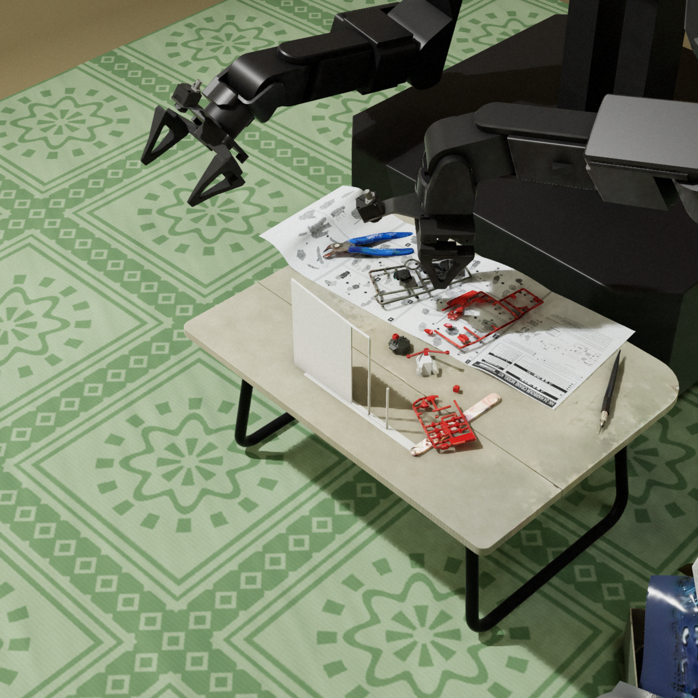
Estimate how far from the lens the black hobby knife at x=605, y=400 is. Reply in plain English.

The black hobby knife at x=605, y=400 appears at a camera distance of 1.53 m.

Distance between the white panel at x=322, y=340 and the black hobby knife at x=605, y=400 please
Reply in plain English.

As the crow flies, the white panel at x=322, y=340 to the black hobby knife at x=605, y=400 is 0.34 m.

Who's closer to the camera, pixel x=153, y=269 or the red parts runner at x=445, y=429? Reply in plain English.

Of pixel x=153, y=269 and the red parts runner at x=445, y=429, the one in front from the camera's view is the red parts runner at x=445, y=429.

Let me know whether the dark grey parts runner at x=404, y=276 is farther from the camera than 0.82 m.

yes

Say the depth of the white panel at x=322, y=340. Reply in plain English.

The estimated depth of the white panel at x=322, y=340 from the camera is 1.52 m.

